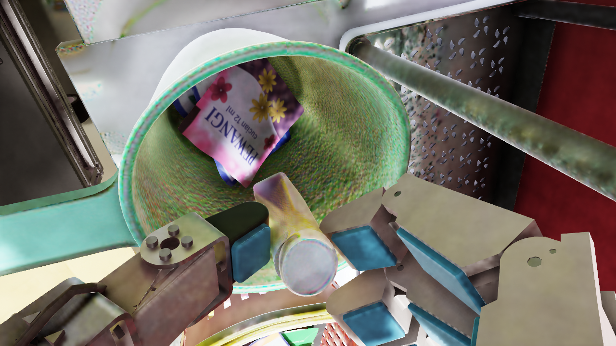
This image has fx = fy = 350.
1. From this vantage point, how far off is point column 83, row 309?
9.4 centimetres.
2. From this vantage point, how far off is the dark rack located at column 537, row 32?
33.7 centimetres.
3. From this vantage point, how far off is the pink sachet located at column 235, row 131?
25.4 centimetres.
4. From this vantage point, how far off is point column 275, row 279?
22.0 centimetres.
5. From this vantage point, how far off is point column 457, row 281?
9.5 centimetres.
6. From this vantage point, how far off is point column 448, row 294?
12.4 centimetres.
